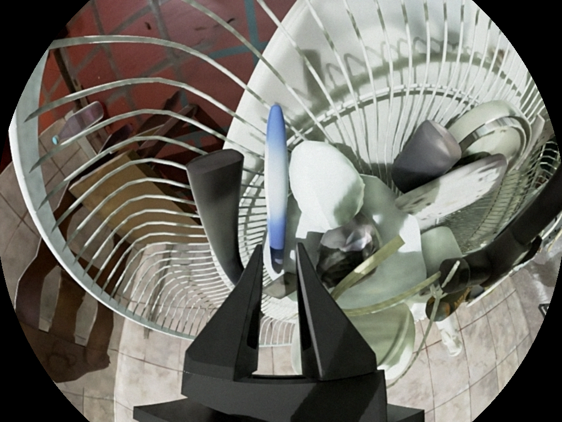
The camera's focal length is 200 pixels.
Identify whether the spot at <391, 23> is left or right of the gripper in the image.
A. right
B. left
A. right
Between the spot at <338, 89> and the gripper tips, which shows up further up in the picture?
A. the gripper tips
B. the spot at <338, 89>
B. the spot at <338, 89>
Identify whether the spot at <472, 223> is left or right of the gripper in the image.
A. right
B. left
A. right
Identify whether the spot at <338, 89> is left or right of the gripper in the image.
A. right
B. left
A. right
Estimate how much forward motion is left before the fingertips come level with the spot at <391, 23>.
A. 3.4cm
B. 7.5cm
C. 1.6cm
A. 3.4cm
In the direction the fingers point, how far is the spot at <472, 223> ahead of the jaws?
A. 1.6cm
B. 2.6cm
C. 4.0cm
C. 4.0cm
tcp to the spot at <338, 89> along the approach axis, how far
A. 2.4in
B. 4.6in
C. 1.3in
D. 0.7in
C. 1.3in
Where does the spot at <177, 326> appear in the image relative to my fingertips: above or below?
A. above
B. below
B. below
